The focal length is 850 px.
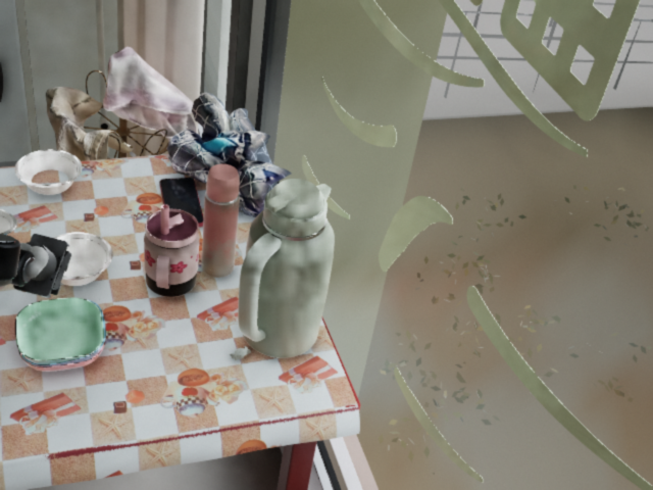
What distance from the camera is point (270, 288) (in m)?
1.433

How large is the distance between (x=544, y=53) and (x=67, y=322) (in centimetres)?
99.1

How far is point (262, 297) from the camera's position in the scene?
1454 mm

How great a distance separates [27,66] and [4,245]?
1.210m

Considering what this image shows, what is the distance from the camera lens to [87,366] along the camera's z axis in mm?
1477

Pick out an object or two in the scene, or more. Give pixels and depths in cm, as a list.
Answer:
- tall pink cylinder [223,239]: 162.5 cm
- pink cloth [126,70]: 206.6 cm
- green dish [49,336]: 149.1 cm
- pink container [178,271]: 157.9 cm
- grey-green container [286,324]: 148.2 cm

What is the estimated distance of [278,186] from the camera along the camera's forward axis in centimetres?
139.5

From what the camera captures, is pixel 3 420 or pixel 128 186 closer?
pixel 3 420

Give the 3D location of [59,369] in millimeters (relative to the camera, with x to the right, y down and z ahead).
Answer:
(-451, 209, 1443)

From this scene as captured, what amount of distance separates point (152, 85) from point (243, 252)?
594 mm

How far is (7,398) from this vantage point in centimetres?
139.9

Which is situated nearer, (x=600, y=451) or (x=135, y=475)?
(x=600, y=451)

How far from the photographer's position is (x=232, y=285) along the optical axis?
1.677m

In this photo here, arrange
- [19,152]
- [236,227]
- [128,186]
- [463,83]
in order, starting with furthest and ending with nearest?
[19,152], [128,186], [236,227], [463,83]

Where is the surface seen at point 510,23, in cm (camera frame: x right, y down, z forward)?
(20.6, -24.7, 95.3)

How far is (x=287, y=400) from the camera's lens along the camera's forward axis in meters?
1.472

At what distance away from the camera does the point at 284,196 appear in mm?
1368

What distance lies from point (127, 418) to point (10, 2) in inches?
51.55
